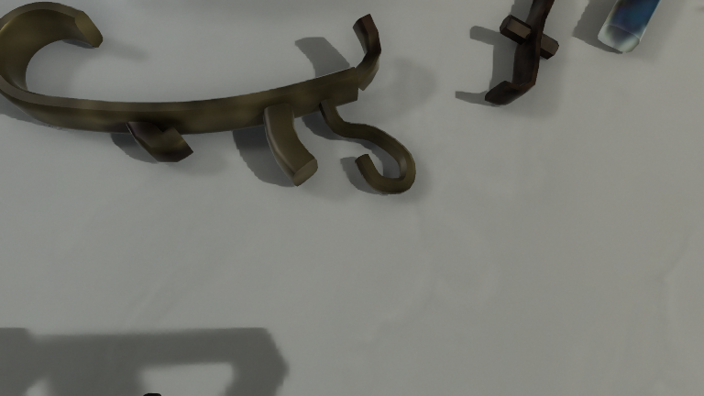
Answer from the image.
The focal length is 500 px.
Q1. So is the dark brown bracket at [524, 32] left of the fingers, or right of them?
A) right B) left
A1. A

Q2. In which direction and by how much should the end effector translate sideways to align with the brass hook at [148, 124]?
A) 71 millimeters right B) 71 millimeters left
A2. B

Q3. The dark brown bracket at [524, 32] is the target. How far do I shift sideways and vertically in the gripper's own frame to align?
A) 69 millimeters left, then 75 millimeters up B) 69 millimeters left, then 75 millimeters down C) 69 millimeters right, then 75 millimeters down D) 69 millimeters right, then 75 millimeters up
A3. D

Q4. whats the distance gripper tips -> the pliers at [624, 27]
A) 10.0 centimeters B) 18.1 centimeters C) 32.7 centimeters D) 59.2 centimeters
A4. B

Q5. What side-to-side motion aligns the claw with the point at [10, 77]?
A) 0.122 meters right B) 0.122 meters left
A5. B

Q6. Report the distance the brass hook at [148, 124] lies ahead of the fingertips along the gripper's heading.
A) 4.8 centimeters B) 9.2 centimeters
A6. B

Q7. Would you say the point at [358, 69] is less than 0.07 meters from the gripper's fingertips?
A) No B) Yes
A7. A

